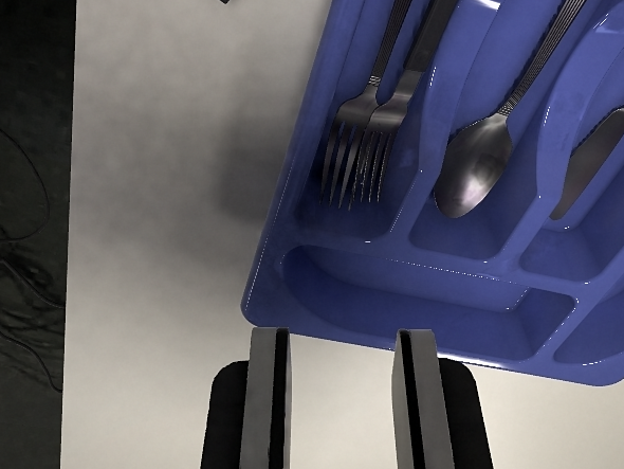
- What's the z-distance of the ribbed fork at (346,112) from the camera, in inches?
- roughly 14.0 inches
- How far back from the lens is the point at (338,416), in inches?
- roughly 23.3 inches
- Can you tell how far the point at (152,464) is from the camera, in inches?
- roughly 26.0 inches
